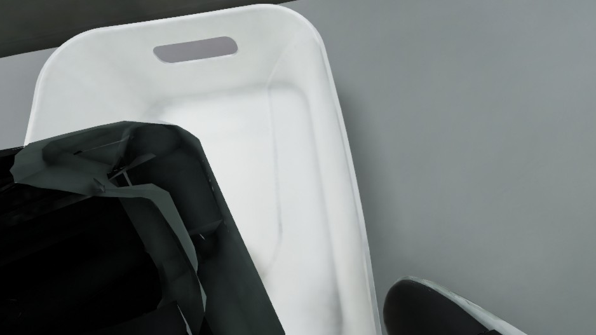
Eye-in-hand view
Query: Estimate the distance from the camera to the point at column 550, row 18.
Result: 25.7 cm.
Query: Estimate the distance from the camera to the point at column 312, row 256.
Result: 21.8 cm.
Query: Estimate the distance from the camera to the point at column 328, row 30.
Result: 27.9 cm.
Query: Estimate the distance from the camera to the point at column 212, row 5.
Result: 48.9 cm.
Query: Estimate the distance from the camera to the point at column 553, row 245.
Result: 20.3 cm.
